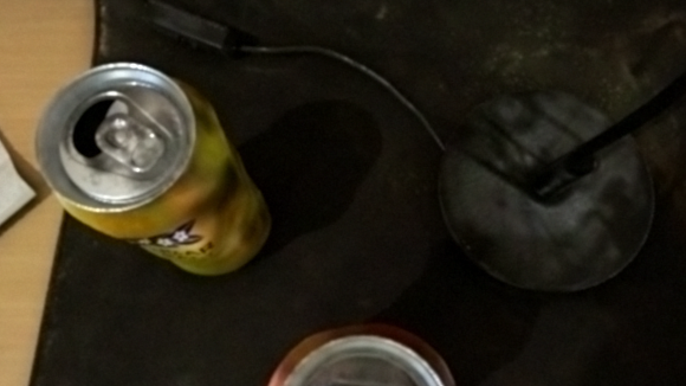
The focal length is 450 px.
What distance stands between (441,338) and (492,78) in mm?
170

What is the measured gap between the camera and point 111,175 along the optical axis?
0.514 ft

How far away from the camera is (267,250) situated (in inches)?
10.36

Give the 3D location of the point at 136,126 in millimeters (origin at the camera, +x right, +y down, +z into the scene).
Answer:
(-71, -22, 161)

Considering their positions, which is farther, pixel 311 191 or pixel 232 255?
pixel 311 191

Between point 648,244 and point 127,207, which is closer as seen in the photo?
point 127,207

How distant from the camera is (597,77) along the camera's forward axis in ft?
0.974

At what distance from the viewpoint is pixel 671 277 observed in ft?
0.832

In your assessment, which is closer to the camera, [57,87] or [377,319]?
[377,319]

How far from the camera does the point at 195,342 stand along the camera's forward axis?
24.6 cm

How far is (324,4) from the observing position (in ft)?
1.010

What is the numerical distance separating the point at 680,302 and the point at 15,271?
1.275ft

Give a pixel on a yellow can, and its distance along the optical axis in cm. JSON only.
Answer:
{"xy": [141, 165], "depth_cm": 15.8}

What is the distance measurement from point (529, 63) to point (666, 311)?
174mm

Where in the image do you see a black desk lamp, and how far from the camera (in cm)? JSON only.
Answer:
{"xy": [526, 226], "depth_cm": 24.4}

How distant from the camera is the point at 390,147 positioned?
0.284 m

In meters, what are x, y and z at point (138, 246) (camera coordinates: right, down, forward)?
(-0.120, 0.033, 0.266)

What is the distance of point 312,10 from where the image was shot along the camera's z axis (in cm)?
30.9

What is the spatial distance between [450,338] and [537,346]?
0.050 m
